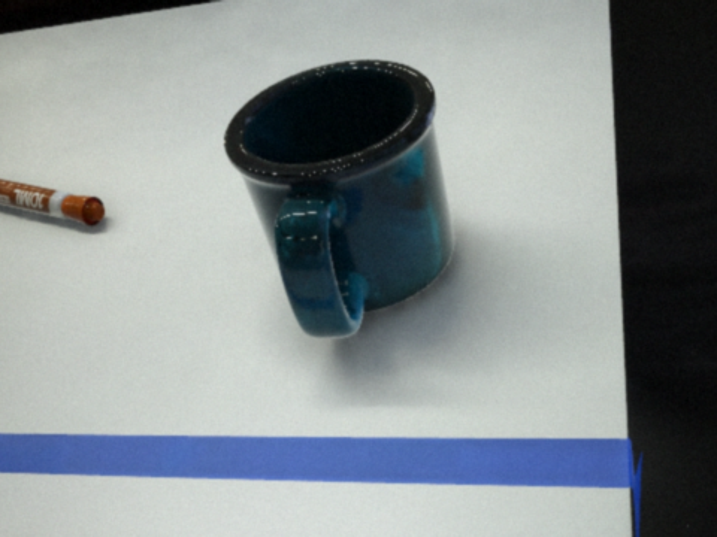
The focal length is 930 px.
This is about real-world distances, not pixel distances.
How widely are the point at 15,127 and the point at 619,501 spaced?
564 millimetres

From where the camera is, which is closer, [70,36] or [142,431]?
[142,431]

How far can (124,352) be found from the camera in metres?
0.487

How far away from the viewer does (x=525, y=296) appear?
453mm

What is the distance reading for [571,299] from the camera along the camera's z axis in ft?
1.460

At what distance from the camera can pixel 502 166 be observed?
0.540m

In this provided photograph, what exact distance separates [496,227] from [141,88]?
360mm

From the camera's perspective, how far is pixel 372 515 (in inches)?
14.77

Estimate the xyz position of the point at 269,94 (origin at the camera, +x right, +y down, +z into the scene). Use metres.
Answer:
(-0.046, -0.089, 0.474)

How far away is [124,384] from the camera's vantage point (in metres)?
0.468

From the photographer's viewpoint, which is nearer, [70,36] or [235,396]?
[235,396]

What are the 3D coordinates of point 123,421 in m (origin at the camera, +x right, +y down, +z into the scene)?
(-0.115, 0.075, 0.448)

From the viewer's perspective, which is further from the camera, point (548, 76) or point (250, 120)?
point (548, 76)

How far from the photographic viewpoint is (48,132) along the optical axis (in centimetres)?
70.9

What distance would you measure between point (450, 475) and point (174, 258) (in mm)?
235

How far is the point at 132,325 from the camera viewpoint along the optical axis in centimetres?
50.3

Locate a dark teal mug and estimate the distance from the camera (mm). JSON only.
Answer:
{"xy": [365, 202], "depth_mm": 423}

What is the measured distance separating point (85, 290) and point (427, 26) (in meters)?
0.331
